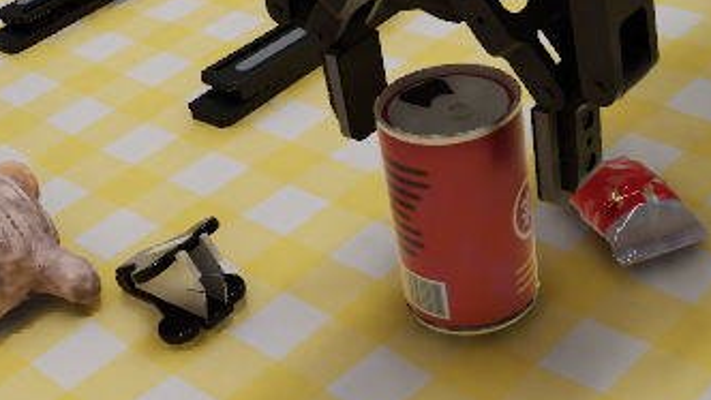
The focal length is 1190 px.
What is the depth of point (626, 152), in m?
0.514
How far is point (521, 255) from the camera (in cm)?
42.3
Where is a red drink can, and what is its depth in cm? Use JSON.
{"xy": [420, 116], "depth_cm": 40.4}
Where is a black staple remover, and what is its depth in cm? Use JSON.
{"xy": [159, 283], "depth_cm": 47.0}
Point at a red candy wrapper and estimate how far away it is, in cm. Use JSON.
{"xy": [613, 195], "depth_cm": 45.8}
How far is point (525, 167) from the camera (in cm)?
41.1
